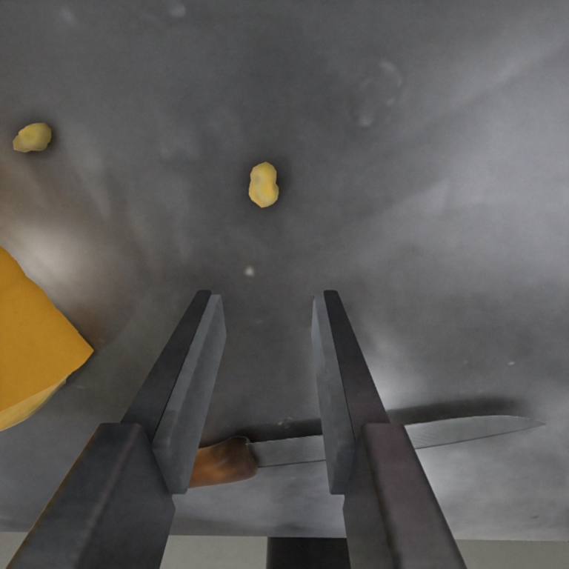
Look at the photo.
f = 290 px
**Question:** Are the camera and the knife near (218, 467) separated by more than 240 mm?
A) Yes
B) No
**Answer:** B) No

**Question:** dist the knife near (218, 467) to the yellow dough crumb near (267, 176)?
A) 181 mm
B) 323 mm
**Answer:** A) 181 mm

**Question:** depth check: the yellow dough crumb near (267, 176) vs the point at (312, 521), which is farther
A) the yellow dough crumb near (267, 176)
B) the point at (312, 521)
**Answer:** B) the point at (312, 521)

